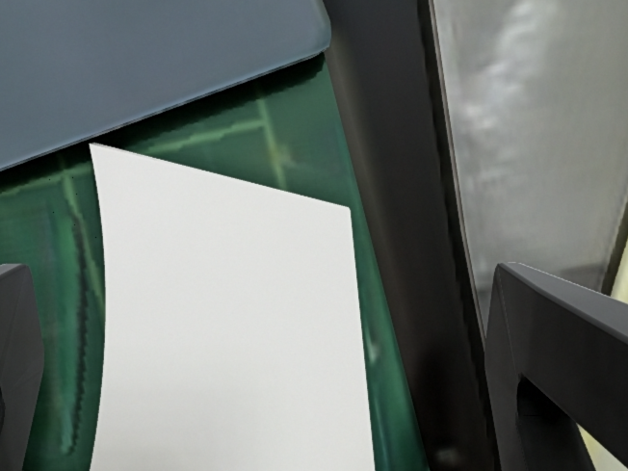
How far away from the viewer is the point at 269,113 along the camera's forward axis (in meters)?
0.118

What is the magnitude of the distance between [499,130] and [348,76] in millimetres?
22

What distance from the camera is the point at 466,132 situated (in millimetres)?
117

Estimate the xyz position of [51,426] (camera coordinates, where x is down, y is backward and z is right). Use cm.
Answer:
(2.7, -12.4, -3.7)

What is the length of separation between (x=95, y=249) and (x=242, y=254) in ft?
0.069

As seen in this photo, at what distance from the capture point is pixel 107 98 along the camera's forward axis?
0.365ft

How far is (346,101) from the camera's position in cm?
12.1

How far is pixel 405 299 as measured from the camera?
126 millimetres

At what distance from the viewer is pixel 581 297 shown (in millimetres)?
80

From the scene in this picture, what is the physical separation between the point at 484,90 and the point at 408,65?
0.012 meters

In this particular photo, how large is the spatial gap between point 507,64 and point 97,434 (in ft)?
0.244

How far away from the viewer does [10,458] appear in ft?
0.305

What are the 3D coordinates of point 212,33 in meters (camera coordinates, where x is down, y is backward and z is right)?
(-0.026, -0.110, -0.013)

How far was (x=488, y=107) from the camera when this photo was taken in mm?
116

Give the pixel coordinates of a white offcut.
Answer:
(247, 392)
